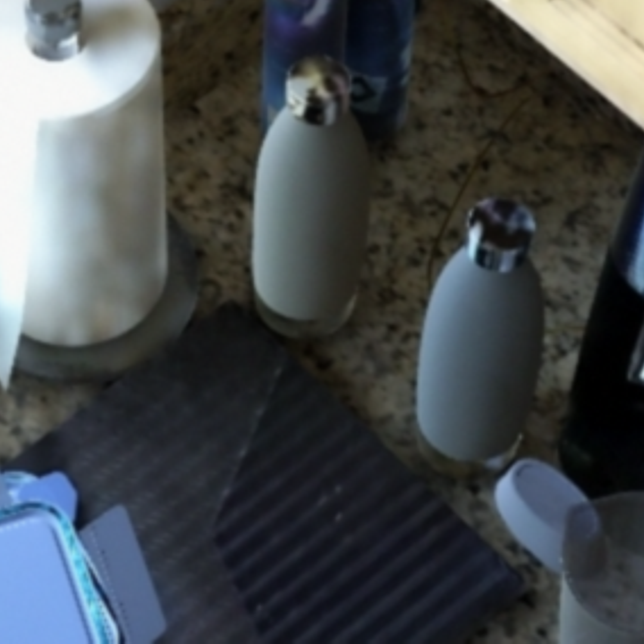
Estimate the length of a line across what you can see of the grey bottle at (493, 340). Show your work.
Real size ≈ 8.1 cm
Endpoints: (424, 330), (541, 347)
Size in the image = √((541 - 424)² + (347 - 330)²) = 118 px
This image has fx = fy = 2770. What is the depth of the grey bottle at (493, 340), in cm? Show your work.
Depth = focal length · real size / size in the image = 2770 · 8.1 / 118 = 190.1 cm
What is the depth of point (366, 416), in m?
2.05
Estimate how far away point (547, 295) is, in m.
2.12
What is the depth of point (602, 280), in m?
1.86
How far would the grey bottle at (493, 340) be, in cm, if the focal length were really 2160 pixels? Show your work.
Depth = focal length · real size / size in the image = 2160 · 8.1 / 118 = 148.3 cm
